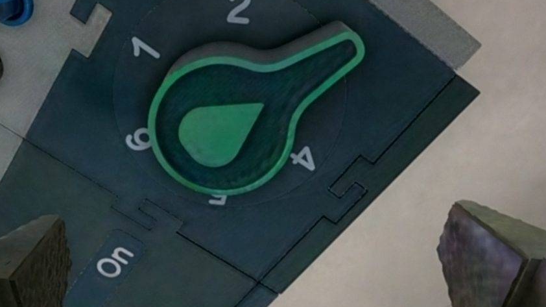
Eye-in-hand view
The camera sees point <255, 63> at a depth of 12.8 cm.
